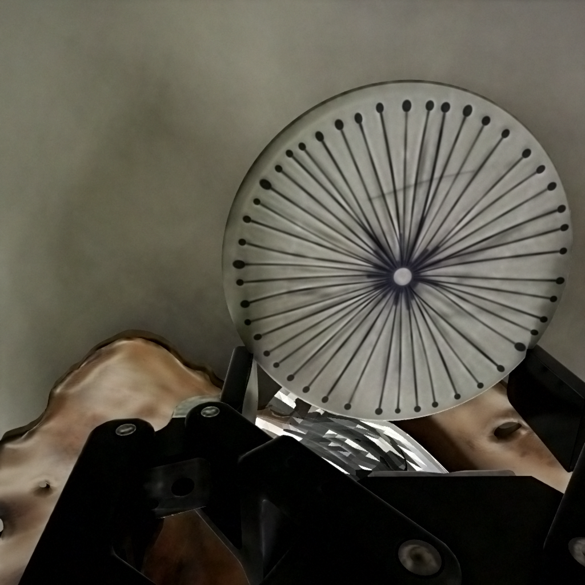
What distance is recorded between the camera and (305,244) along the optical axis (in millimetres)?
134

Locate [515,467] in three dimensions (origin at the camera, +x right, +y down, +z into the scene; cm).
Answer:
(9.9, 7.8, 20.9)

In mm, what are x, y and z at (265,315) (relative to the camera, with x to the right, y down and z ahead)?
(-8, 7, 141)

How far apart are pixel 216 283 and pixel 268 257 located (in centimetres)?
10.4

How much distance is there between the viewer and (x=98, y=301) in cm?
24.0

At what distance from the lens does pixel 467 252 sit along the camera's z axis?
13.6cm

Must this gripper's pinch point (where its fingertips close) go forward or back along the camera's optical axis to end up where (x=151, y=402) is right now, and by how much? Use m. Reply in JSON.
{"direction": "forward", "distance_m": 0.050}

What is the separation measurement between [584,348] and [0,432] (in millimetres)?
320

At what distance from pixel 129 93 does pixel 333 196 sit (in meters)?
0.131

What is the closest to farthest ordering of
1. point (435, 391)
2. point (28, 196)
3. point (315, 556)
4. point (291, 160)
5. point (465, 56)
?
point (315, 556)
point (291, 160)
point (435, 391)
point (465, 56)
point (28, 196)

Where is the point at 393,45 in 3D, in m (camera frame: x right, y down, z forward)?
(0.043, -0.105, 0.200)

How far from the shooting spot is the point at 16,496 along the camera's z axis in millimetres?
220

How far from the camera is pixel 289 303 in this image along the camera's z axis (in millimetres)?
140

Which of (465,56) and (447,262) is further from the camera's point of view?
(465,56)

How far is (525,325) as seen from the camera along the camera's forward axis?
0.469ft

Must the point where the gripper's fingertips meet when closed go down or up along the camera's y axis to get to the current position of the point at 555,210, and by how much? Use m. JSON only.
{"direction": "up", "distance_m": 0.045}

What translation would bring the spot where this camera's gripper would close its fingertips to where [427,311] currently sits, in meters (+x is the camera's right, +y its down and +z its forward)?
(0.010, -0.016, -0.027)

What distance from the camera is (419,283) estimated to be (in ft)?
0.454

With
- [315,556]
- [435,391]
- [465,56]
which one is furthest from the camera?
[465,56]

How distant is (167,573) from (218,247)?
18.2 cm

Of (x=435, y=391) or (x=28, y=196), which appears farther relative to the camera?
(x=28, y=196)

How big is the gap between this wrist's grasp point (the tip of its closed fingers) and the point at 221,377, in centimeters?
11.0

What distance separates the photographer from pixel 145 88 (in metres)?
0.208

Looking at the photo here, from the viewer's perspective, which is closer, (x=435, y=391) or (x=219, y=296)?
(x=435, y=391)

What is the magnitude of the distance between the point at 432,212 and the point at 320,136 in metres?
0.038

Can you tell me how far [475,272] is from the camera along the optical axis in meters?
0.138

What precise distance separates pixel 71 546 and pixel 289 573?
3.5 cm
